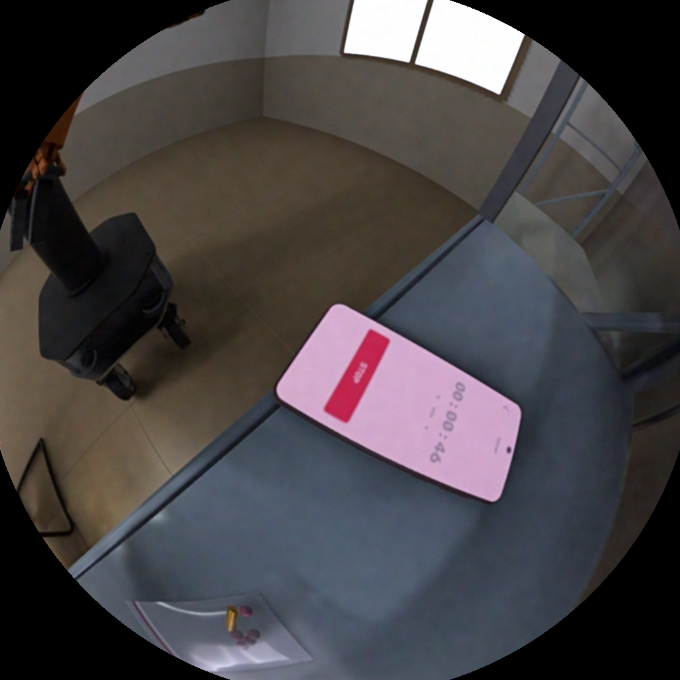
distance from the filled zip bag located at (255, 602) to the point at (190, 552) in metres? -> about 0.046 meters
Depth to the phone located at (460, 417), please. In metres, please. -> about 0.131 meters
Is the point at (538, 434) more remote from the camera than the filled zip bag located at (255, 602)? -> yes
